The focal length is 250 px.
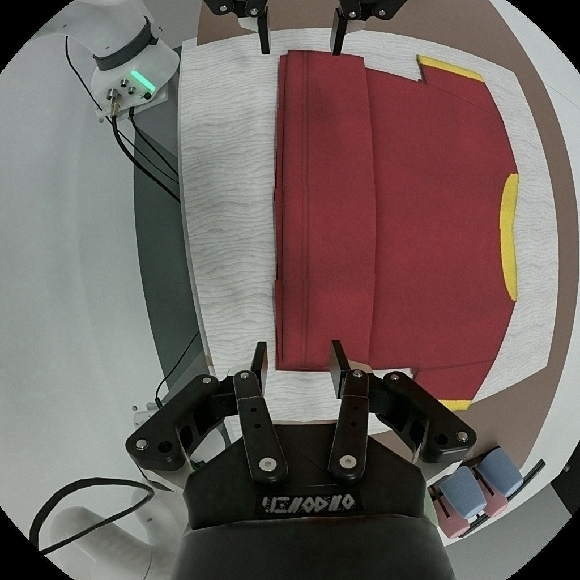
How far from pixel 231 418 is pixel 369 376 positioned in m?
0.17

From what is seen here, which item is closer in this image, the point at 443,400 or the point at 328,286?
the point at 328,286

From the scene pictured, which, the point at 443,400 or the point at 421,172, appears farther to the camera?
the point at 443,400

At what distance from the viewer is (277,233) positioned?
0.19 m

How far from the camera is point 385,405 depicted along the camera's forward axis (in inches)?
4.38

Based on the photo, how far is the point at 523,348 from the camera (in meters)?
0.22

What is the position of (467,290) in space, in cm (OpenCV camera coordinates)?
(17.2, 0.0, 20.0)

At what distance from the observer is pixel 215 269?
20.3 centimetres

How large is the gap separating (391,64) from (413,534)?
325mm

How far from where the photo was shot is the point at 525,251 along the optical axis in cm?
19.7

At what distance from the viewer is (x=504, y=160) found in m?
0.18

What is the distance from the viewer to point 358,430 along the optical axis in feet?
0.26

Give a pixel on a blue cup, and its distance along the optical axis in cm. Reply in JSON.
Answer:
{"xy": [465, 487], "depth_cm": 29.4}

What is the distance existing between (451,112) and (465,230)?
0.13 m

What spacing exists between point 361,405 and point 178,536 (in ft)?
1.21

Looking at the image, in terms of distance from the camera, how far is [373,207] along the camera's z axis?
18.2cm

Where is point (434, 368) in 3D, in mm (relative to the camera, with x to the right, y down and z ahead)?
(144, 79, 213)

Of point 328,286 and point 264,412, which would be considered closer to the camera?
point 264,412
